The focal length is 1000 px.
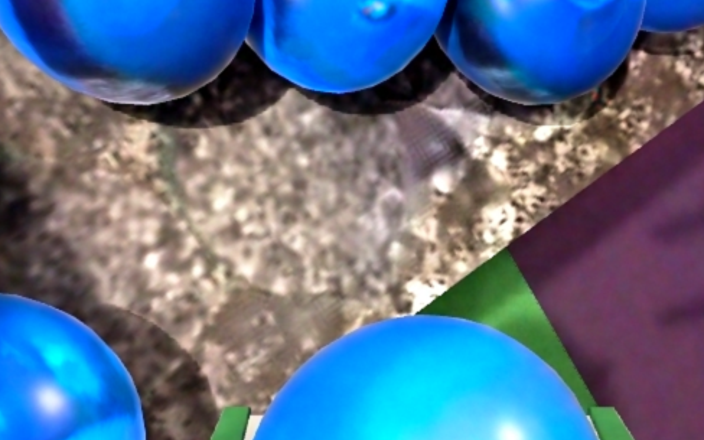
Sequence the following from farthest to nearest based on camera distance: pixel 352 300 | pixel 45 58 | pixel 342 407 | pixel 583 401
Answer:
pixel 583 401 → pixel 352 300 → pixel 45 58 → pixel 342 407

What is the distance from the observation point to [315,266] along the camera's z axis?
11.93 inches

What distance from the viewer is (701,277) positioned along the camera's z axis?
140.4 cm

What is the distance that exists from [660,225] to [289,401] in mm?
1290

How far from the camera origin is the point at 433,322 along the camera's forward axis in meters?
0.159

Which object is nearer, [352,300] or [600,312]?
[352,300]

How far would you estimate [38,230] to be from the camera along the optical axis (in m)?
0.266

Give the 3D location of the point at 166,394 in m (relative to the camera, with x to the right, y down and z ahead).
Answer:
(-0.052, 0.049, 0.280)

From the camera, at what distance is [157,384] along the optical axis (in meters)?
0.279

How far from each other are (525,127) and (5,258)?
0.174m

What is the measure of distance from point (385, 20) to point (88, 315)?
0.365ft

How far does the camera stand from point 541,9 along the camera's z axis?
0.919 ft

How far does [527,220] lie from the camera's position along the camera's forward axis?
0.341 meters

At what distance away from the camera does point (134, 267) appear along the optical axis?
27.7 cm

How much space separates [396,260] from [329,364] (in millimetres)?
163

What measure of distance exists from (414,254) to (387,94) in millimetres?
51

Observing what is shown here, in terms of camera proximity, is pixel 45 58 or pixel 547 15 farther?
pixel 547 15

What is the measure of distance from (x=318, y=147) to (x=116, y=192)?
63 millimetres

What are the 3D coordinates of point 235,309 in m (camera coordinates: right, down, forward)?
(-0.034, 0.026, 0.291)

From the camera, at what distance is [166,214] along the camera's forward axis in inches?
11.10

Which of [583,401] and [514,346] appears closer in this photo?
[514,346]

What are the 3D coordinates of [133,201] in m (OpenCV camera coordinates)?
(-0.060, -0.005, 0.278)

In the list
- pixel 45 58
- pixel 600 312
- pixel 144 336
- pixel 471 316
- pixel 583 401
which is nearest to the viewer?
pixel 45 58
